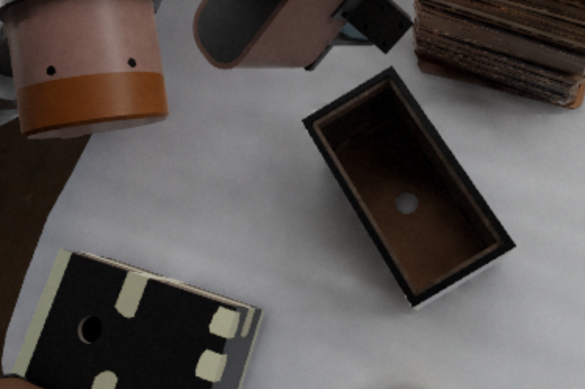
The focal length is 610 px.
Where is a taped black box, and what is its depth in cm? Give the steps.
Position in the image: (171, 325)
Edges: (34, 312), (242, 383)
Size in the image = sqrt((242 - 34)^2 + (383 - 312)^2) = 220 px
Real size ≈ 23.2 cm
Depth = focal length * real size / size in the image = 610 * 23.2 / 220 = 64.3 cm
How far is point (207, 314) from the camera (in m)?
0.611
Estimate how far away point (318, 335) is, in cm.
68.9
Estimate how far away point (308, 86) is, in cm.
78.2
